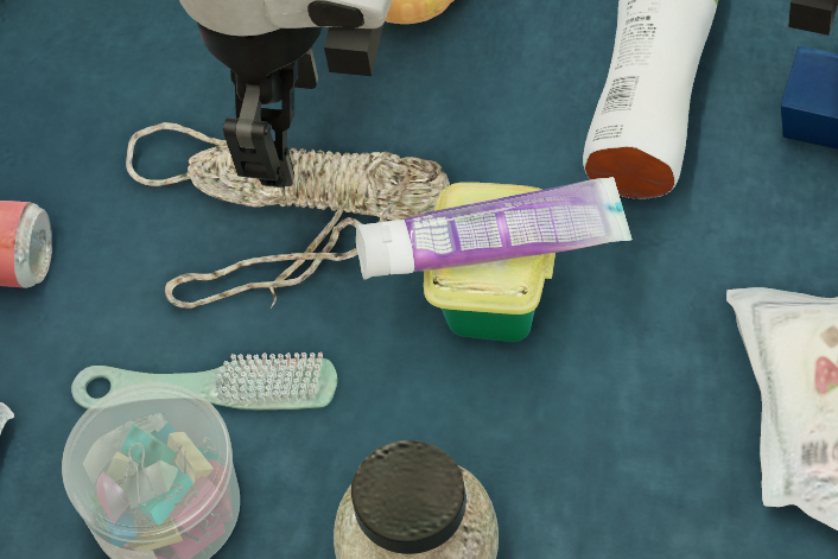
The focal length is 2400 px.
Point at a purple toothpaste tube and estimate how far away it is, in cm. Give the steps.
Location: (494, 220)
Endpoints: (357, 252), (622, 207)
Size in the image = sqrt((622 - 357)**2 + (252 - 207)**2) = 269 px
Physical size ~ 16.7 cm
Depth = focal length * physical size / size in the image = 2400 * 16.7 / 269 = 149.0 cm
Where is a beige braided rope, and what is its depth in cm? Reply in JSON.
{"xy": [419, 184], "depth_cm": 155.4}
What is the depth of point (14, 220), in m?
1.539
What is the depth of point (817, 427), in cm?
143.8
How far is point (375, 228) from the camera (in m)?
1.453
